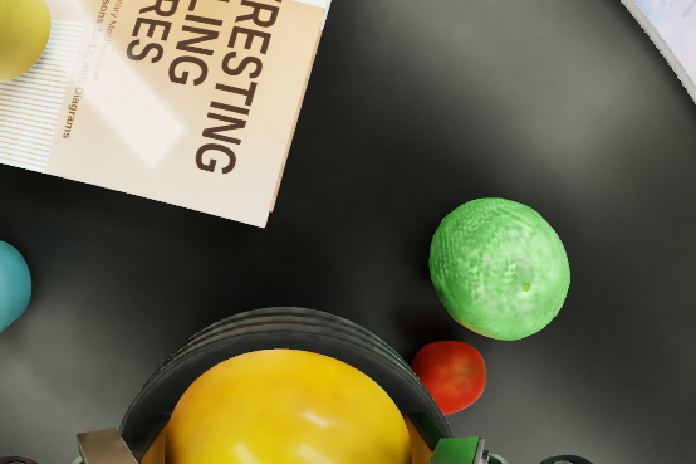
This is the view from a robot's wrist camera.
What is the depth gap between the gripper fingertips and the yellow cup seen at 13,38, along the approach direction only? ~5 cm.
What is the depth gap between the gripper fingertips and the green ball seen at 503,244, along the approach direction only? ~8 cm.
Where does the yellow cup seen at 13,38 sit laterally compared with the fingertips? Left 13 cm.
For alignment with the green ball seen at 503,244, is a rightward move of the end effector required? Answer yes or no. Yes.
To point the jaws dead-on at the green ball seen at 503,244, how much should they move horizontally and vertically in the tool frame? Right 10 cm, up 6 cm.
